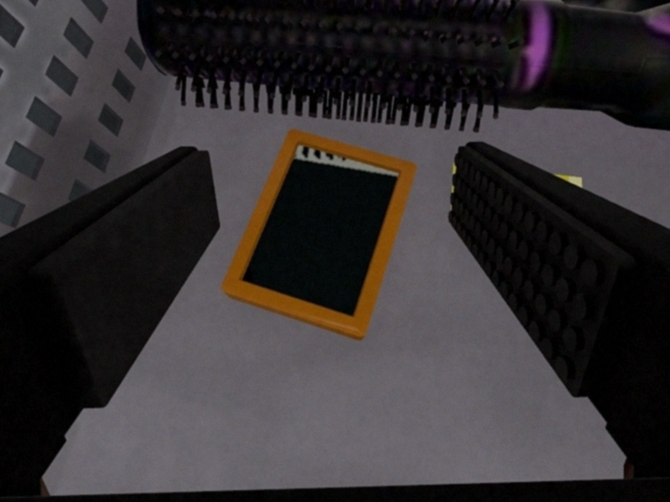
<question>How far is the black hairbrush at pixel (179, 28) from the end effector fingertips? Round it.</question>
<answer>approx 6 cm</answer>
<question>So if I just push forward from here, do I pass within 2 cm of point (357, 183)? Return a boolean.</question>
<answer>True</answer>
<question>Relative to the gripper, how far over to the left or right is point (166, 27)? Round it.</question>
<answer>For point (166, 27): 4 cm to the left.</answer>
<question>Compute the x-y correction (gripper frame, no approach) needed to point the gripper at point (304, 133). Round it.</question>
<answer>It needs 1 cm to the left and 1 cm up.</answer>
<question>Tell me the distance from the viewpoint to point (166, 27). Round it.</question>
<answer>Somewhere near 11 cm.</answer>
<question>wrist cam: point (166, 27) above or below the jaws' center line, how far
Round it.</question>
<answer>Looks like 4 cm up.</answer>
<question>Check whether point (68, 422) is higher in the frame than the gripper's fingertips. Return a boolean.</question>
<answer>False.</answer>
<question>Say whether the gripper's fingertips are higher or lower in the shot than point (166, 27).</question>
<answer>In the shot, the gripper's fingertips appear lower than point (166, 27).</answer>
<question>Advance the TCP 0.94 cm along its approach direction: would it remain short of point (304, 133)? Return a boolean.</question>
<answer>True</answer>
